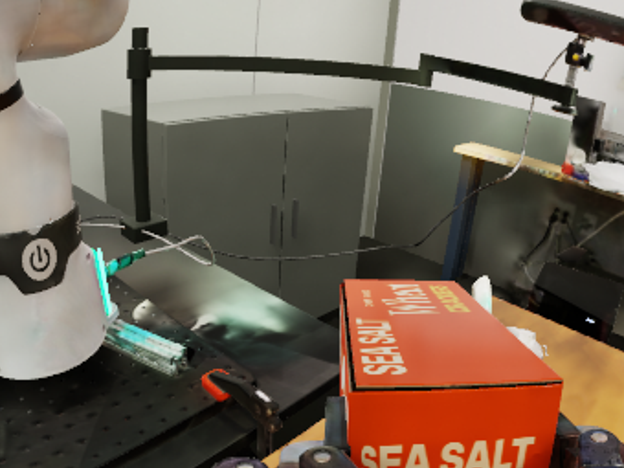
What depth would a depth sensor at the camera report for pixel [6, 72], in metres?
0.325 m.
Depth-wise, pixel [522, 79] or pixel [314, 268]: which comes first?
Pixel [522, 79].
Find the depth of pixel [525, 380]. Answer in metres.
0.119 m.
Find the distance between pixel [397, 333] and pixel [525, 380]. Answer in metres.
0.052 m.
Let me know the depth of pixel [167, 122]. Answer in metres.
1.324 m.
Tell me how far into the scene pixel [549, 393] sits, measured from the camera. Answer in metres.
0.118 m.
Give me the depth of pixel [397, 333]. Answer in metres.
0.162 m.
